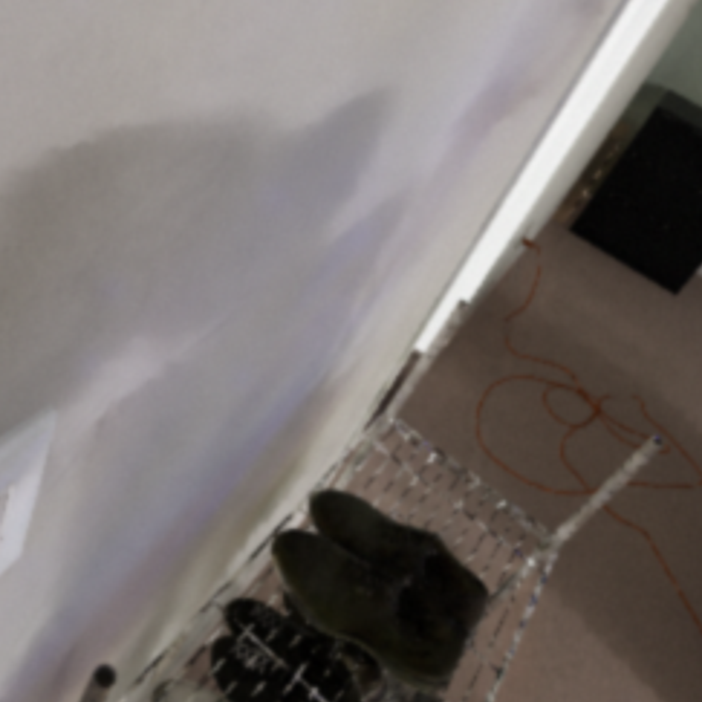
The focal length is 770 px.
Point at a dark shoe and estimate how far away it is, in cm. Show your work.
Pixel: (408, 654)
Opposite edges: (277, 574), (462, 657)
Apparent size = sqrt((462 - 277)^2 + (657 - 574)^2) = 203 px
Physical size ≈ 28.1 cm
Depth = focal length * physical size / apparent size = 770 * 28.1 / 203 = 106.6 cm
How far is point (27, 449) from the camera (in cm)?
34.4
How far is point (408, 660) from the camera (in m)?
1.093
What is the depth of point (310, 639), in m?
1.529
